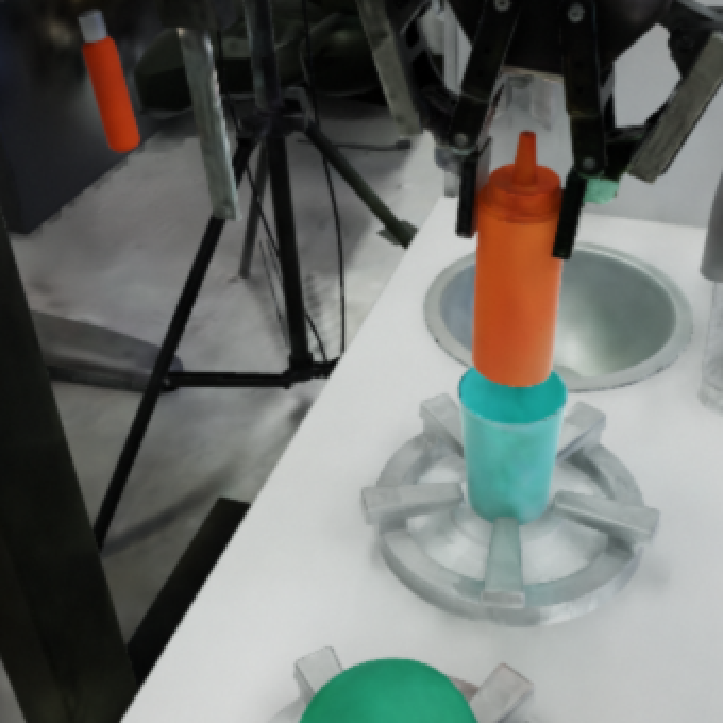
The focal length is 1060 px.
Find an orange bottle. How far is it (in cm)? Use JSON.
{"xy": [526, 311], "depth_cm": 43.1}
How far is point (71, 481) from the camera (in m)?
0.735
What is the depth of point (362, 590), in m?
0.489
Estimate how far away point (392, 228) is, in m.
1.134
